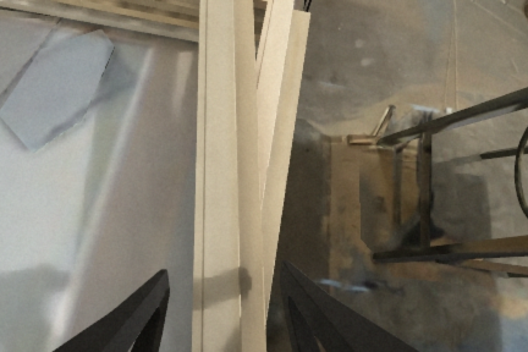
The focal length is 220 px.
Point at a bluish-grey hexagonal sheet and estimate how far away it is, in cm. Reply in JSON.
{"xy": [78, 64], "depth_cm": 22.7}
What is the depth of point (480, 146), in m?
1.176
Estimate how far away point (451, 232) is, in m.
1.061
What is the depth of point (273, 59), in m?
0.173
